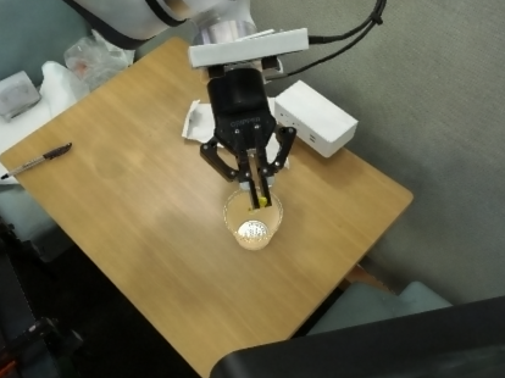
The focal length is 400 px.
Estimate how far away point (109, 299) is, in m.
1.429
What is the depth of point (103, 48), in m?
1.251
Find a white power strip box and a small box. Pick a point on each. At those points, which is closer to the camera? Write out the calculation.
White power strip box: pixel (327, 139), depth ~ 67.8 cm
Small box: pixel (5, 99), depth ~ 116.0 cm
Comparison: 67.8 < 116.0
Closer: white power strip box
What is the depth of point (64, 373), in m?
1.222
